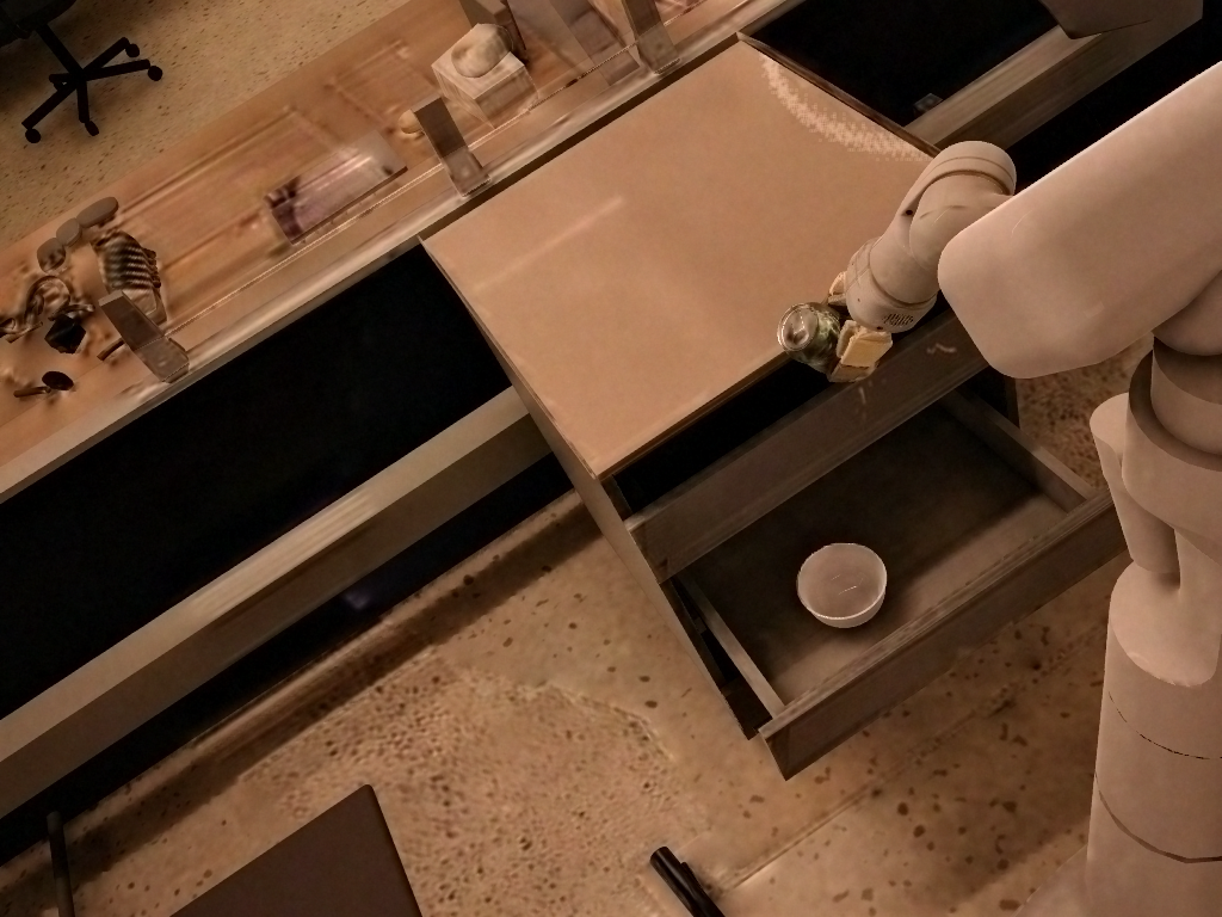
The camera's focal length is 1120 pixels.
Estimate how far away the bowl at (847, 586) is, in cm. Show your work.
Physical span ≈ 12.9 cm
Opposite edges: (812, 614), (874, 552)
Apparent span = √((874 − 812)² + (614 − 552)²) = 88 px
Depth = focal length × physical span / apparent span = 1120 × 12.9 / 88 = 164.2 cm
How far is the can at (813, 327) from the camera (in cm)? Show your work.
Physical span ≈ 6.7 cm
Opposite edges: (797, 360), (825, 304)
Apparent span = √((825 − 797)² + (360 − 304)²) = 63 px
Depth = focal length × physical span / apparent span = 1120 × 6.7 / 63 = 119.1 cm
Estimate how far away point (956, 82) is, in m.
2.265
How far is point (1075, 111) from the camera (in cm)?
250.3
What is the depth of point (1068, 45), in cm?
219.2
